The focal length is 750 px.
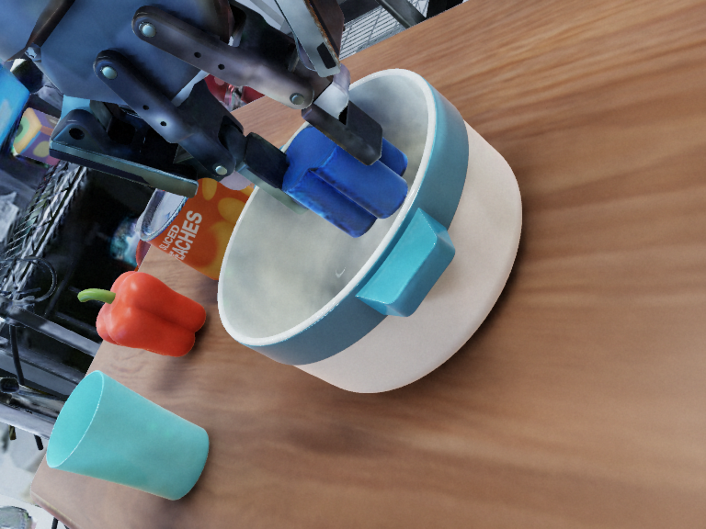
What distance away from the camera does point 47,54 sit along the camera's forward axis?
0.269 m

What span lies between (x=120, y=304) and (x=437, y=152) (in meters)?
0.252

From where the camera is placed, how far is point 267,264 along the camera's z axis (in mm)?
344

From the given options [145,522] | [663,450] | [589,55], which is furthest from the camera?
[145,522]

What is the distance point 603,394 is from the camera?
22.3 centimetres

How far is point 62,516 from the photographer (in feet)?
1.584

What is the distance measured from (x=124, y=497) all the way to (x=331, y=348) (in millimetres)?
234

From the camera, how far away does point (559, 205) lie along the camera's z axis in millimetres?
278

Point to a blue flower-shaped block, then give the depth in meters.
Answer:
(357, 187), 0.305 meters

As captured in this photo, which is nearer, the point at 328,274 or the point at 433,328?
the point at 433,328

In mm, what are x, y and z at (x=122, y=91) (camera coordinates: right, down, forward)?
(-84, -63, 272)

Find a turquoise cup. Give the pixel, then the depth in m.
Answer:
[104,438], 0.344 m

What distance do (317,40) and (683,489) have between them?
0.582ft

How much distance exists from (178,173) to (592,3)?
19.2cm

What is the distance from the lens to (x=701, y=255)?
0.221 metres

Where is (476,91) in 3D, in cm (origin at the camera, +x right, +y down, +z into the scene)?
(5.9, -8.3, 36.0)

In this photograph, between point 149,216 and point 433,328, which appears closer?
point 433,328

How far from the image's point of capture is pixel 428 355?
0.269 metres

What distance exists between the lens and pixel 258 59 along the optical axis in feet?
0.874
